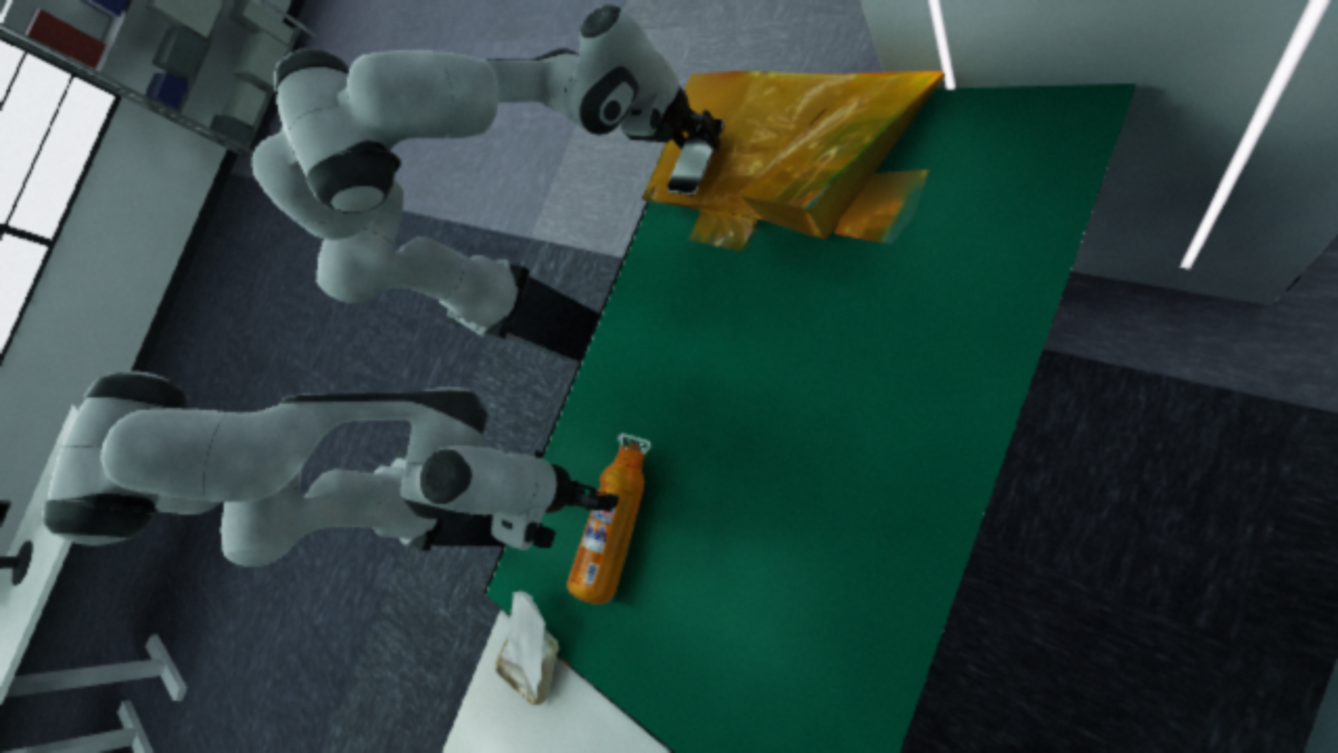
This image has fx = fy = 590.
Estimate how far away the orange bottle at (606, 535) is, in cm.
100.3
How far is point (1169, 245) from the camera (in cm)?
121.3
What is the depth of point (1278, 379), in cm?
124.3
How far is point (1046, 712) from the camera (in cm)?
130.7
